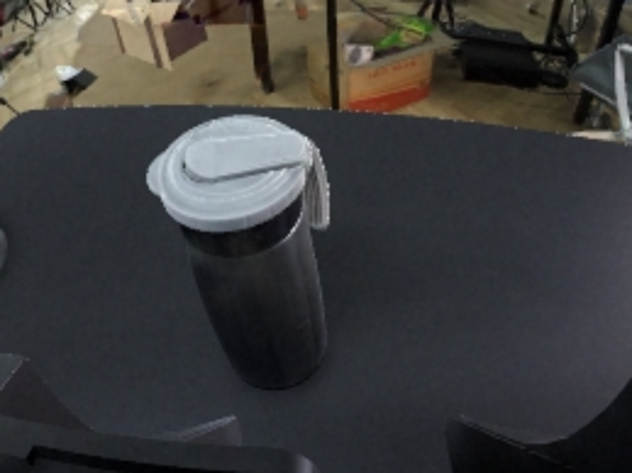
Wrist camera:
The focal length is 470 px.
### How far into the scene is the light grey lid located at (240,167), counting from the camera? [centimeters] Digits only.
25

### how far away is the dark cylindrical container located at (276,276) from the camera in this shot
[centimeters] Digits only.
29

### The spot at pixel (520,269) or the spot at pixel (450,125), which one's closer?
spot at pixel (520,269)

### Along the viewing direction, how far away is the spot at pixel (172,162)? [centimeters] Digits only.
26

